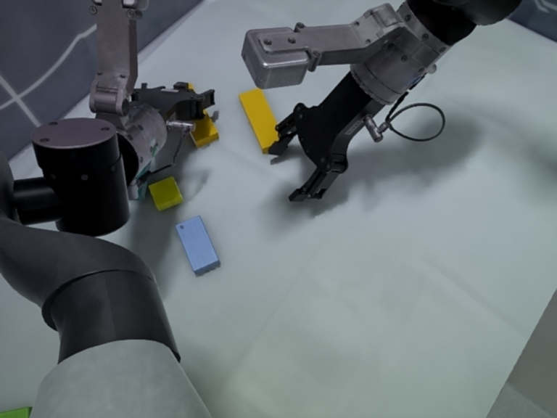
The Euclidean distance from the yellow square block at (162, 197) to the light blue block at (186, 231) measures 0.05 m.
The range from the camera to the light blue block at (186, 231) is 0.49 m.
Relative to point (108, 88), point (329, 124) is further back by 0.08 m.
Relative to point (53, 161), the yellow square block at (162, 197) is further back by 0.21 m.
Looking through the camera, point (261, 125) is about 0.55 m away.
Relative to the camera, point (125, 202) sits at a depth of 0.35 m.
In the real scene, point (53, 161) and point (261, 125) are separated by 0.29 m, point to point.
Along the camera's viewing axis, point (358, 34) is 0.36 m out.
